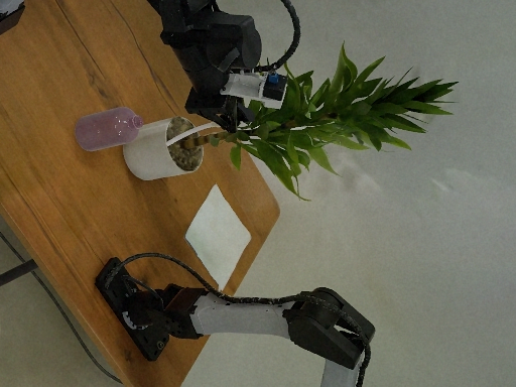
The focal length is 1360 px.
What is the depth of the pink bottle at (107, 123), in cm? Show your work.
Actual span ≈ 6.3 cm
Edges: (104, 110), (113, 145)
Apparent span = √((113 − 104)² + (145 − 110)²) = 36 px
Depth = focal length × actual span / apparent span = 1360 × 6.3 / 36 = 238.0 cm
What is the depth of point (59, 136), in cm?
237.4
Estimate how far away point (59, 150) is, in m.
2.37
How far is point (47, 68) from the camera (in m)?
2.38
